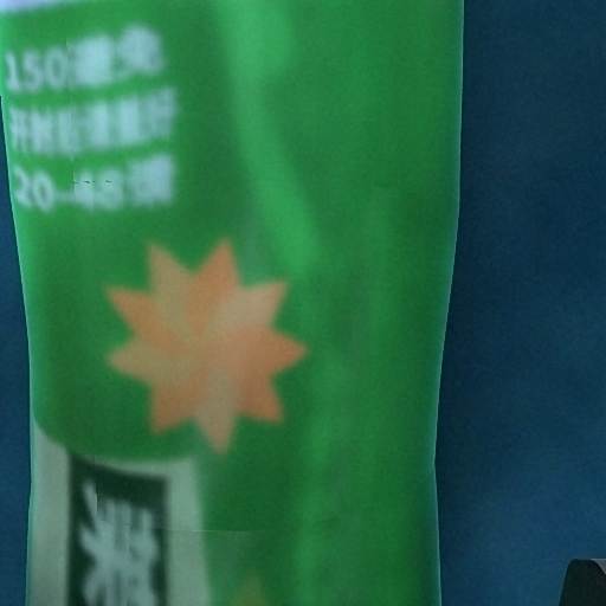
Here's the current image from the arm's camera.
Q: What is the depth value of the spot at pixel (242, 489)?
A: 65 mm
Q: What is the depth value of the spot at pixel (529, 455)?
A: 123 mm
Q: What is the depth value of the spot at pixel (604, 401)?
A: 122 mm
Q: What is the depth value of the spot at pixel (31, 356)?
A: 76 mm
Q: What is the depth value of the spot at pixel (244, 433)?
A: 64 mm
